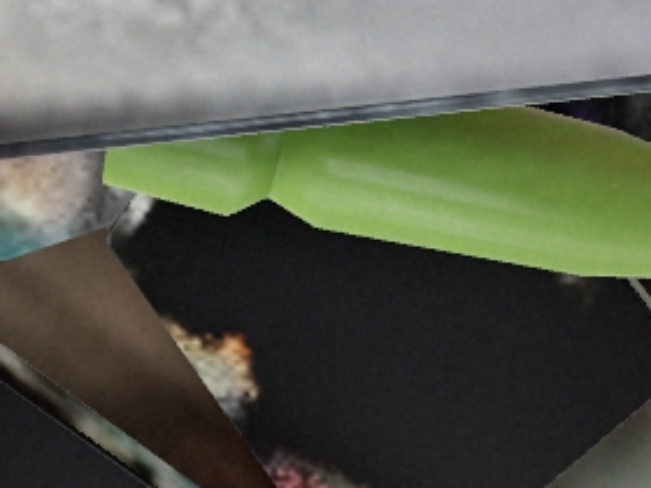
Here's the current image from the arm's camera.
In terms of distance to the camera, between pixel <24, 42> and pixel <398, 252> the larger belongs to pixel <398, 252>.
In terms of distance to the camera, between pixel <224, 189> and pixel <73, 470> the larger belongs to pixel <73, 470>.
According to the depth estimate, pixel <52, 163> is 0.117 m from the camera.
